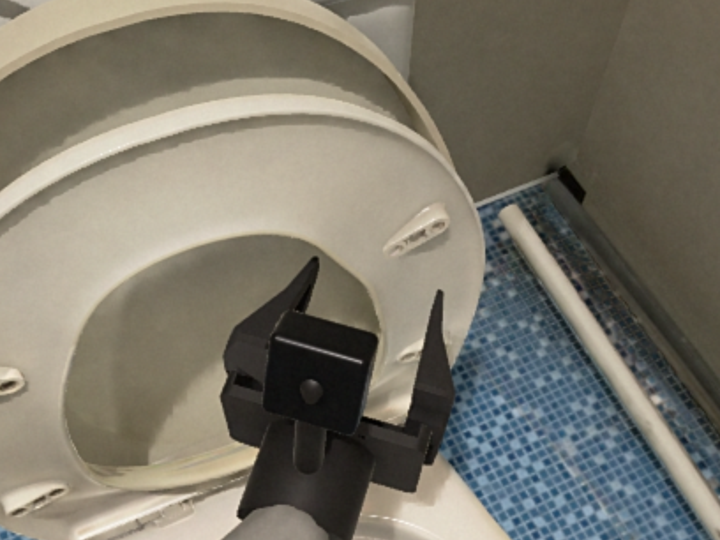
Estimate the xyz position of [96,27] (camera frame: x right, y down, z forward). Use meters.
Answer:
(-0.117, -0.107, 0.409)

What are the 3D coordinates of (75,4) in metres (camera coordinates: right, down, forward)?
(-0.129, -0.120, 0.420)

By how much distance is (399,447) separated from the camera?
1.397 ft

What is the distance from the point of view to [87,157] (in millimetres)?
371

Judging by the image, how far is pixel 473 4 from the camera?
1.03m

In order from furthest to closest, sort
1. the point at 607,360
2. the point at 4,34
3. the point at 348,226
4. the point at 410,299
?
1. the point at 607,360
2. the point at 410,299
3. the point at 348,226
4. the point at 4,34

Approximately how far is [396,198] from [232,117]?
0.13 meters

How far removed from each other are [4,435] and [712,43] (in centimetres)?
86.7

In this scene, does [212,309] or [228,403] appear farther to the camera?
[212,309]

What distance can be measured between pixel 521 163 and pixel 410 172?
898mm

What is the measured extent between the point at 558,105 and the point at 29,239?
3.230ft

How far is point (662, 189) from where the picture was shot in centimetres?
122.6

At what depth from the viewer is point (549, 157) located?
136.7 centimetres

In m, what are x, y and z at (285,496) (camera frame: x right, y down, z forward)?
(-0.034, 0.103, 0.414)

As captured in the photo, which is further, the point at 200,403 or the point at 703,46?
the point at 703,46

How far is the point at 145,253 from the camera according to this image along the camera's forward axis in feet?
1.38

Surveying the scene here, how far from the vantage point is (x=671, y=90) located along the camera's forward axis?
1.14 m

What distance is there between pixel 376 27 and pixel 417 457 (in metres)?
0.26

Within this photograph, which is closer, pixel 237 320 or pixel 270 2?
pixel 270 2

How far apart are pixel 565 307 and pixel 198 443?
66.8cm

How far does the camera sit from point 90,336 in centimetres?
60.3

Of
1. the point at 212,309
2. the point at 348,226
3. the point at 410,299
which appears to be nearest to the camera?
the point at 348,226

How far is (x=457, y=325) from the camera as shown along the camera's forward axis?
650mm
